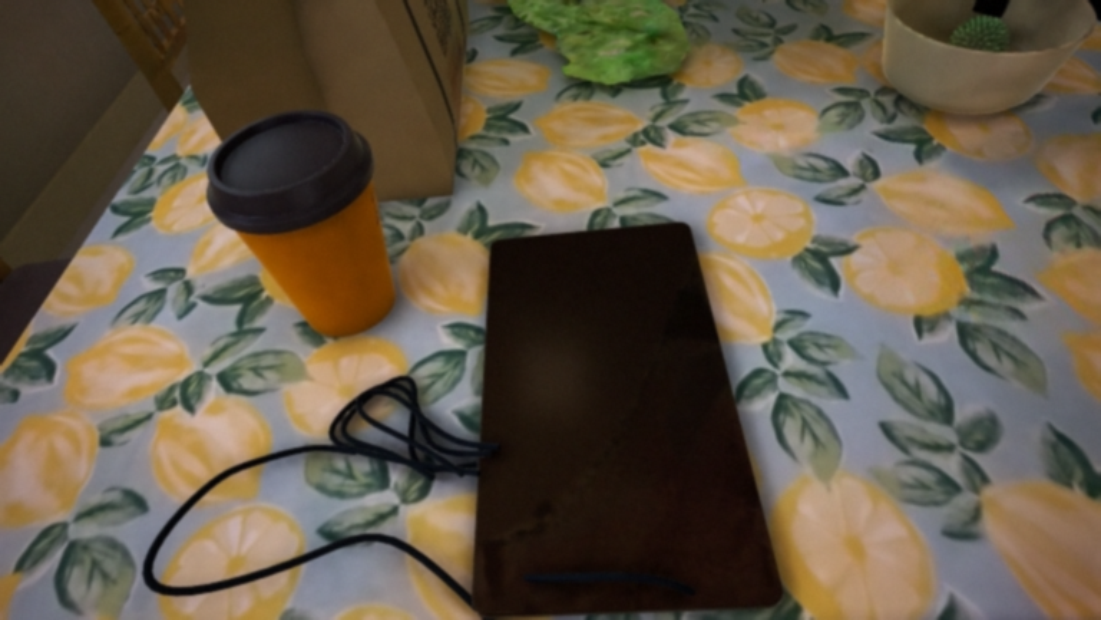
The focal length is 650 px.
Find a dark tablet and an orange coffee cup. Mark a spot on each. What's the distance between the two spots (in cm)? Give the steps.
Dark tablet: pixel (635, 481), depth ≈ 34.4 cm
Orange coffee cup: pixel (334, 233), depth ≈ 36.8 cm
Difference in the image plane ≈ 21.4 cm
Depth difference = 36.8 - 34.4 = 2.4 cm
Total distance = √(difference in the image plane² + depth difference²) = √(21.4² + 2.4²) = 21.5 cm
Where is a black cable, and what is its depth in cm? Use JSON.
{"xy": [148, 569], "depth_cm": 29.4}
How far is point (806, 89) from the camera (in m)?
0.574
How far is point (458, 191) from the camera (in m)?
0.526
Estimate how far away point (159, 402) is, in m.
0.416
